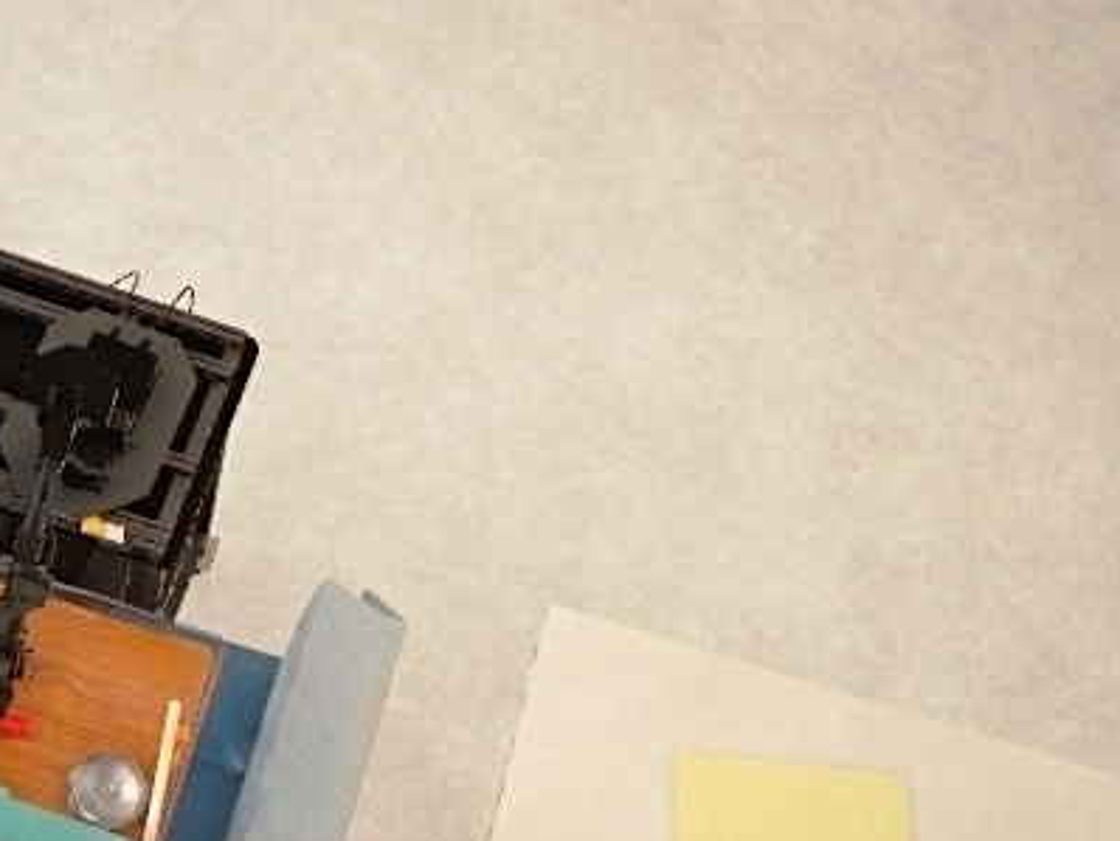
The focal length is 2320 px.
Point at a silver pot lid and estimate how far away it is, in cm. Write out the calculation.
Position in the image: (116, 797)
Edge pixels: (64, 791), (148, 791)
Span in pixels = 148 - 64 = 84 px
Real span ≈ 9.6 cm
Distance = focal length · real span / span in pixels = 2320 · 9.6 / 84 = 265.1 cm
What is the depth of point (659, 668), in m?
2.800
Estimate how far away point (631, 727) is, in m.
2.760
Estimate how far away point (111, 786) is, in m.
2.659
